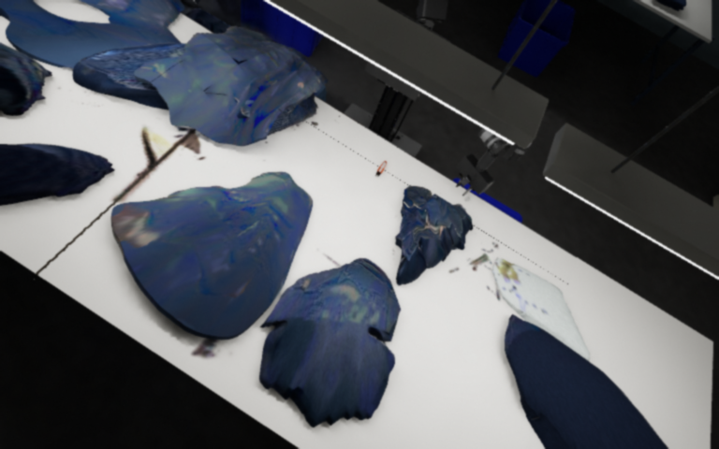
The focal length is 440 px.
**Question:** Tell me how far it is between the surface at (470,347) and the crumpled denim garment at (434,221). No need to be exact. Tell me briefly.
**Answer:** About 0.5 meters, straight-line.

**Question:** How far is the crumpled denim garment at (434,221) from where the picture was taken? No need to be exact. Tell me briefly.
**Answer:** 1.8 meters, roughly.

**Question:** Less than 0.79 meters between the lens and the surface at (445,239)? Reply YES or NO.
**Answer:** NO

